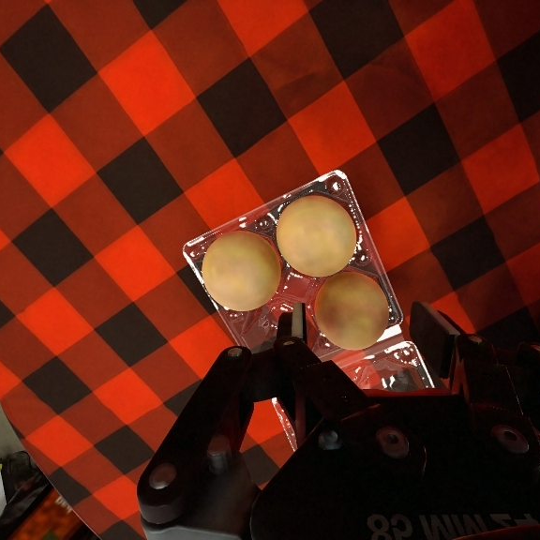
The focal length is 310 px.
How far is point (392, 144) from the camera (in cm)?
19.3
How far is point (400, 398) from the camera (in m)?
0.090
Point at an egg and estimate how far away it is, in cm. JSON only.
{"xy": [358, 305], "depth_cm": 15.9}
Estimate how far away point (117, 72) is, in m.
0.181
